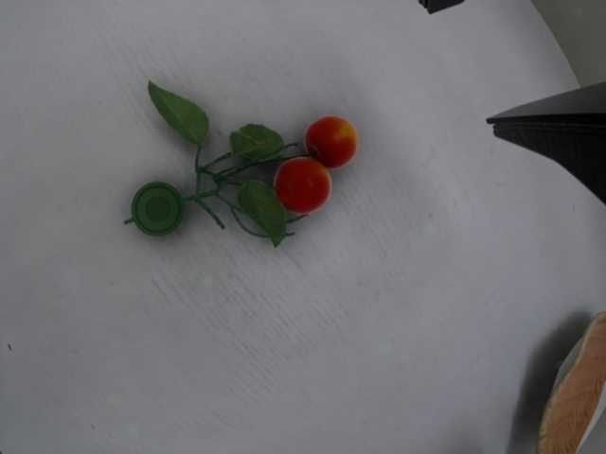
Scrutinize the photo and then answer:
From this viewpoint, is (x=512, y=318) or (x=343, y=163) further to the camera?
(x=512, y=318)

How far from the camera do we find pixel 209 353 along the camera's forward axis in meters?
0.123

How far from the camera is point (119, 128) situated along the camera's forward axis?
0.370 ft

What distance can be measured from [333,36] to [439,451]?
296 mm

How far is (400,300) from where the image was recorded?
145 millimetres

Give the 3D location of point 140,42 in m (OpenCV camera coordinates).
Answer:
(-0.086, -0.098, 0.113)

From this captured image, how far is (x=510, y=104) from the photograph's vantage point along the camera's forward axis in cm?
16.8

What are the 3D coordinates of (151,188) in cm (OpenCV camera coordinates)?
(-6.1, -1.6, 10.6)

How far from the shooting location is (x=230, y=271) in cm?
12.6

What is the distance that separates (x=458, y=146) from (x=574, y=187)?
0.177 m

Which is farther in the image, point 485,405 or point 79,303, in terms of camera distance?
point 485,405

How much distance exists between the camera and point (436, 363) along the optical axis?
0.499ft

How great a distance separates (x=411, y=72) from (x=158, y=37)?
0.144 meters

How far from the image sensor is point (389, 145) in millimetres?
143

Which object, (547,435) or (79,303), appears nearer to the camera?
(79,303)

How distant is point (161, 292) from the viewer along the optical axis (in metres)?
0.119

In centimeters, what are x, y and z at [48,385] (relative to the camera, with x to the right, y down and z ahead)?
(-14.6, 9.1, 10.1)

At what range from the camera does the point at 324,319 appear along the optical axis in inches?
5.34

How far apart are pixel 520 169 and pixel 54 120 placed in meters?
0.299

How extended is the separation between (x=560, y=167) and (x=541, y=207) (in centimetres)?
5.9

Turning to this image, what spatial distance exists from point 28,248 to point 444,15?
0.304m
